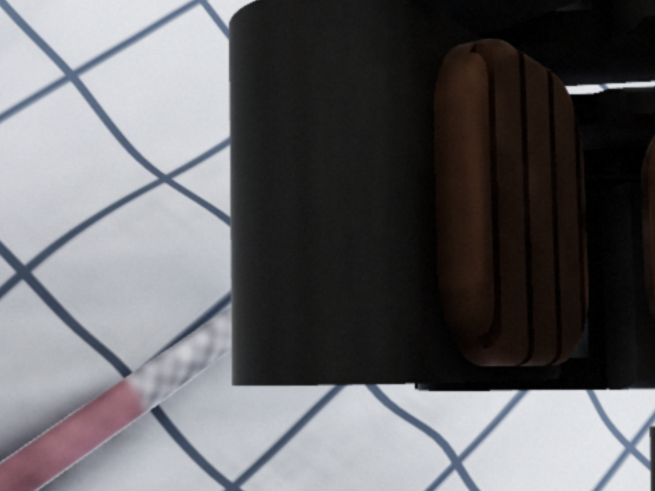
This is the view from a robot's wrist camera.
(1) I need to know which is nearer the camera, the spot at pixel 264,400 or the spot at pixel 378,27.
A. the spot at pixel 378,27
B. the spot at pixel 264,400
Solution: A. the spot at pixel 378,27
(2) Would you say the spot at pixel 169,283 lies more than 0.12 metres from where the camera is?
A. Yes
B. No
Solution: A. Yes
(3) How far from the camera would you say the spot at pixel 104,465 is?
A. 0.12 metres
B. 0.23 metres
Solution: B. 0.23 metres
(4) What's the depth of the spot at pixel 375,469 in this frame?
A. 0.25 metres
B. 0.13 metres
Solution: A. 0.25 metres
